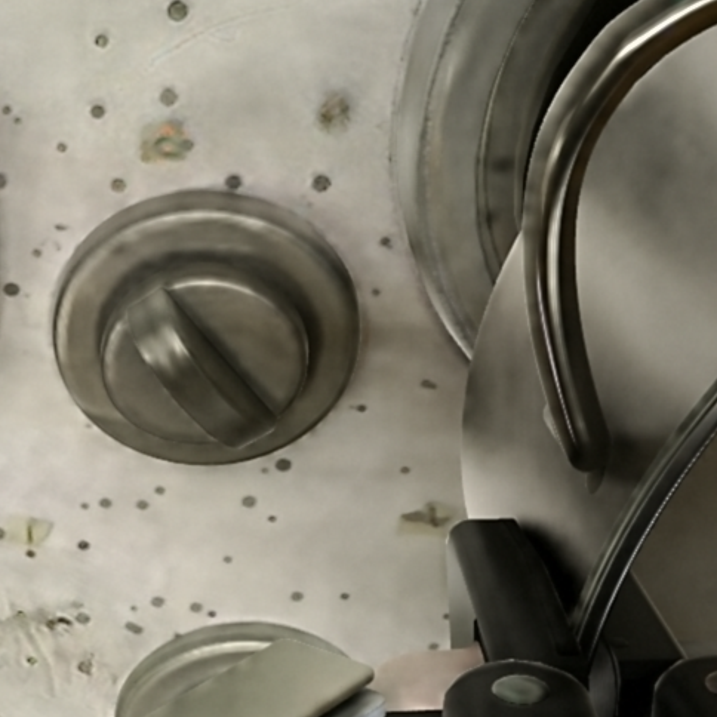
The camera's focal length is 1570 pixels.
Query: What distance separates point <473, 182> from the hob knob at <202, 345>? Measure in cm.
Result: 5.1 cm.
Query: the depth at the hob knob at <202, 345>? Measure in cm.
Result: 25.7 cm.
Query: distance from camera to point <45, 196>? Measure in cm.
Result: 25.8 cm.
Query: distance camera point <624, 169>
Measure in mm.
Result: 164 mm.
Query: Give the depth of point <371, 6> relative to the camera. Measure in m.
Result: 0.245 m.
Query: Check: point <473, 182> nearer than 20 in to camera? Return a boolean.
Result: True
